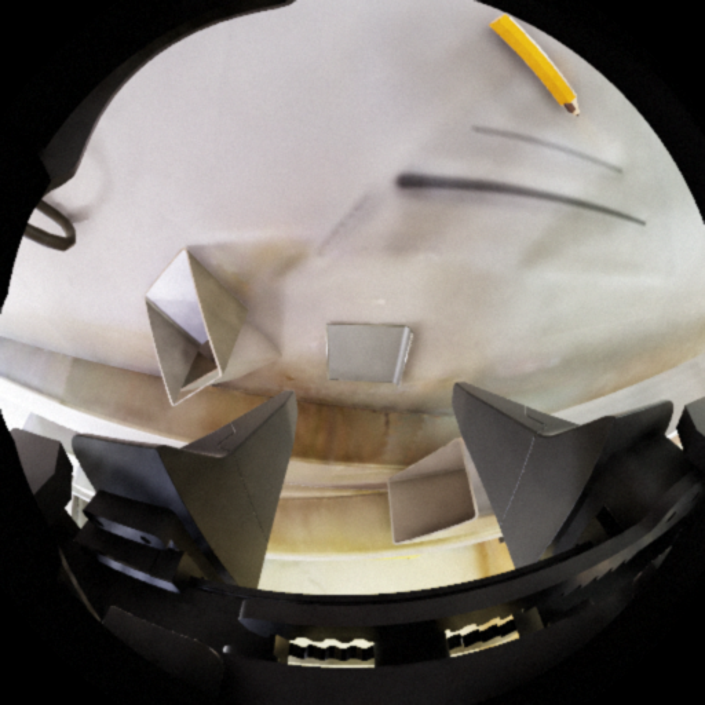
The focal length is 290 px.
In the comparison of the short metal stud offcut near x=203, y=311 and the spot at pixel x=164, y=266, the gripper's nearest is the short metal stud offcut near x=203, y=311.
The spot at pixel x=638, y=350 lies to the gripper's right.
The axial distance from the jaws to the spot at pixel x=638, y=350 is 2 inches.
